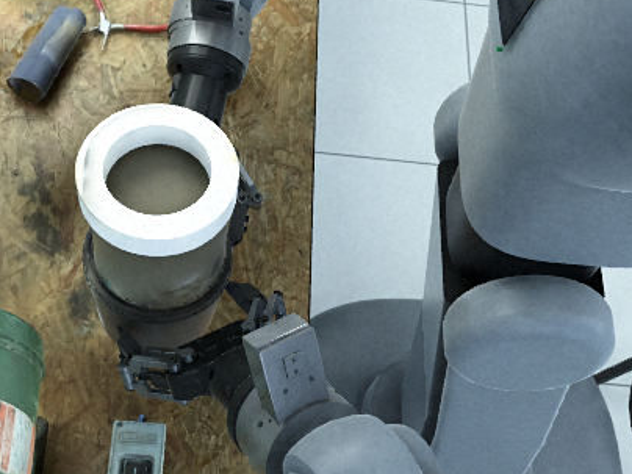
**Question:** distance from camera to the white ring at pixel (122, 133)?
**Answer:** 28.8 inches

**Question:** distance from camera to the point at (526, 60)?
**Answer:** 26.0 inches

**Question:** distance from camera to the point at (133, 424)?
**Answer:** 34.1 inches

